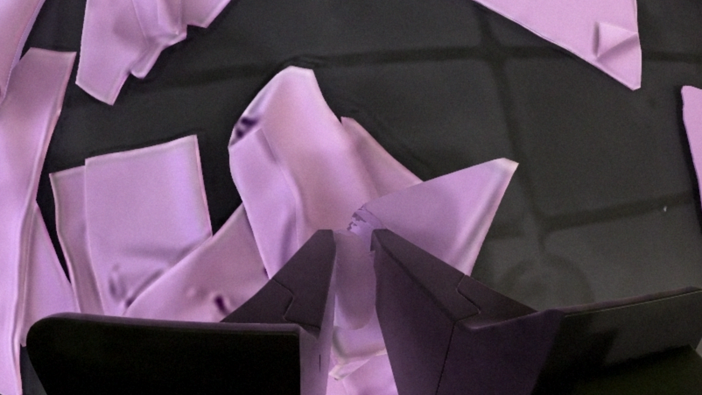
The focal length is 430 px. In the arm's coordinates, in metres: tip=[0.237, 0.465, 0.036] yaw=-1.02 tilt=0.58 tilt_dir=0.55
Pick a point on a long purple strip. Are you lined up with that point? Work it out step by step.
Long purple strip: at (0, 171)
Spot straight below the gripper: (333, 258)
Error right in the image ≈ -0.161 m
Error up in the image ≈ 0.038 m
Image right, in the arm's axes = (cos(yaw), sin(yaw)) = (cos(-1.02), sin(-1.02)) = (0.523, -0.852)
Image up, in the arm's axes = (-sin(yaw), cos(yaw)) = (0.852, 0.523)
Move = error right · image right + error up · image up = -0.161 · (0.523, -0.852) + 0.038 · (0.852, 0.523) = (-0.052, 0.157) m
Goal = tip + move = (0.237, 0.465) + (-0.052, 0.157) = (0.185, 0.622) m
Distance to move = √((-0.052)² + 0.157²) = 0.165 m
Lined up (within 0.02 m)? 0.165 ≥ 0.02, so no
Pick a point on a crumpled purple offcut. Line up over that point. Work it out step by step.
Crumpled purple offcut: at (140, 22)
Spot straight below the gripper: (333, 258)
Error right in the image ≈ -0.090 m
Error up in the image ≈ 0.111 m
Image right, in the arm's axes = (cos(yaw), sin(yaw)) = (cos(-1.02), sin(-1.02)) = (0.523, -0.852)
Image up, in the arm's axes = (-sin(yaw), cos(yaw)) = (0.852, 0.523)
Move = error right · image right + error up · image up = -0.090 · (0.523, -0.852) + 0.111 · (0.852, 0.523) = (0.048, 0.135) m
Goal = tip + move = (0.237, 0.465) + (0.048, 0.135) = (0.285, 0.600) m
Distance to move = √(0.048² + 0.135²) = 0.143 m
Lined up to begin with (within 0.02 m)? 0.143 ≥ 0.02, so no
